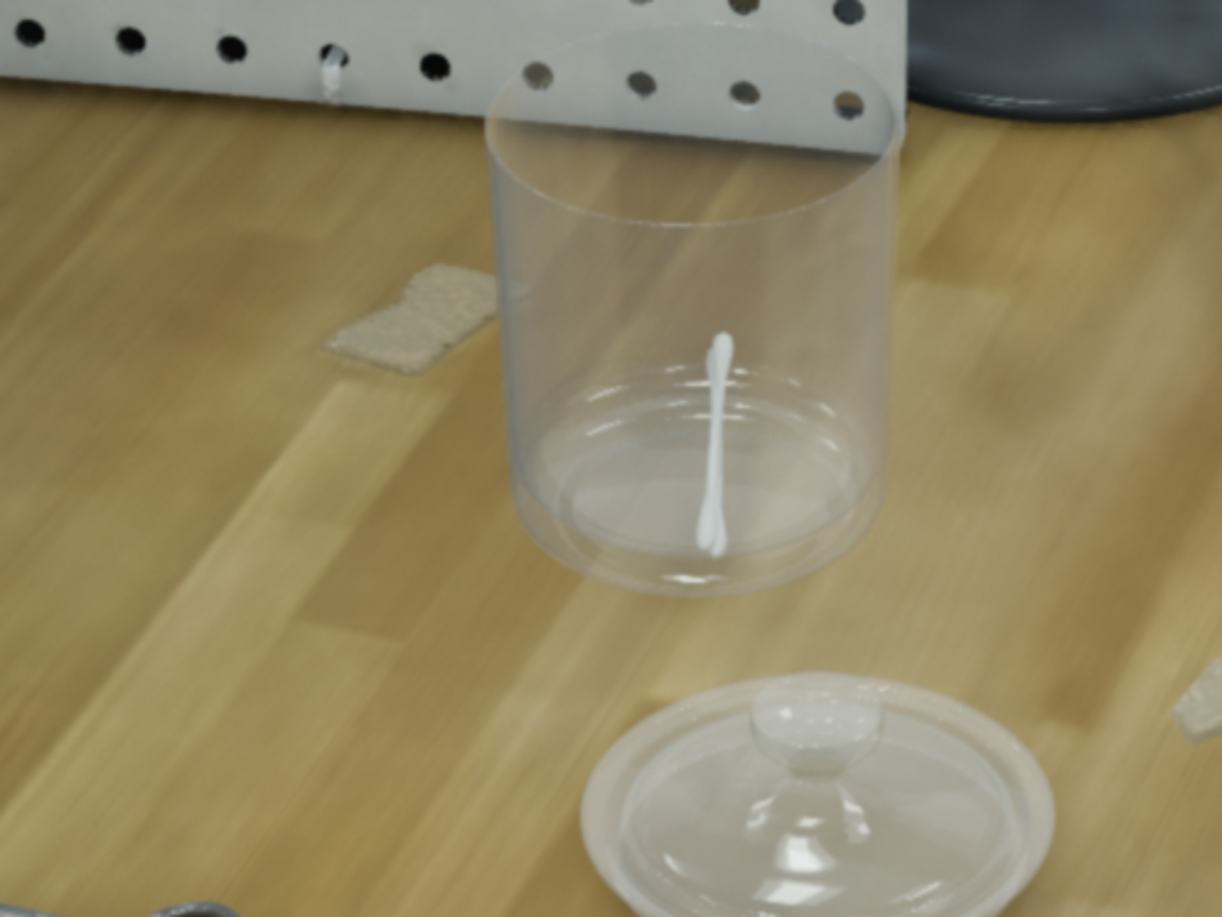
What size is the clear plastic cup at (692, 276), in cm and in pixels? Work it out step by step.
Physical size: about 12.5 cm
Edges: (692, 22), (692, 596)
Apparent size = 596 - 22 = 574 px
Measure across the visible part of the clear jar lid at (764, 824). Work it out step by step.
Physical size: about 9.3 cm
Edges: (580, 824), (1054, 824)
Apparent size = 1054 - 580 = 474 px
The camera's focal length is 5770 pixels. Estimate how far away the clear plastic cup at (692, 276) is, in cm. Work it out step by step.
Depth = focal length * physical size / apparent size = 5770 * 12.5 / 574 = 125.7 cm
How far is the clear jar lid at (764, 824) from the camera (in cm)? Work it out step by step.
Depth = focal length * physical size / apparent size = 5770 * 9.3 / 474 = 113.2 cm
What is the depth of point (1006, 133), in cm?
138.8
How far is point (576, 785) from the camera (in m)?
1.168
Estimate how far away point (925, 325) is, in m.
1.314
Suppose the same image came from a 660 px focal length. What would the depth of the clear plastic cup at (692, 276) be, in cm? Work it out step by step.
Depth = focal length * physical size / apparent size = 660 * 12.5 / 574 = 14.4 cm
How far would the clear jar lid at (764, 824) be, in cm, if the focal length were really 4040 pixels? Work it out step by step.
Depth = focal length * physical size / apparent size = 4040 * 9.3 / 474 = 79.3 cm
